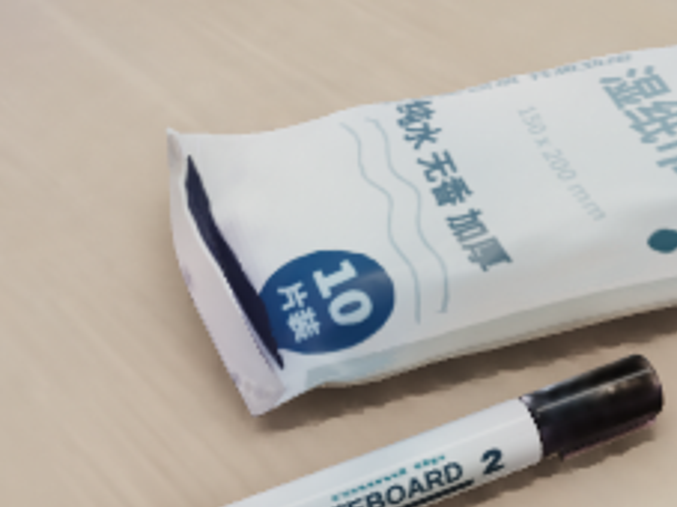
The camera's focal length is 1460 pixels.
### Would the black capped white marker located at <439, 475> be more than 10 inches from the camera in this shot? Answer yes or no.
Yes.

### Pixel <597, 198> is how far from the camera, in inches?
The range from the camera to pixel <597, 198> is 13.9 inches.

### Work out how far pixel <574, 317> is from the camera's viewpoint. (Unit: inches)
By my estimate, pixel <574, 317> is 13.7 inches from the camera.

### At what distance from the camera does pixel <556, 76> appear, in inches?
Pixel <556, 76> has a depth from the camera of 15.6 inches.

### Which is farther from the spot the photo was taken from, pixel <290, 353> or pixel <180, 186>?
When pixel <290, 353> and pixel <180, 186> are compared by camera distance, the farther is pixel <180, 186>.

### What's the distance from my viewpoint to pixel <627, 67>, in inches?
The range from the camera to pixel <627, 67> is 15.4 inches.

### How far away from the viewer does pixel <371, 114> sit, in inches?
The camera sees pixel <371, 114> at a depth of 15.2 inches.

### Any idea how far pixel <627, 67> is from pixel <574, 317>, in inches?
Taking depth into account, pixel <627, 67> and pixel <574, 317> are 3.2 inches apart.

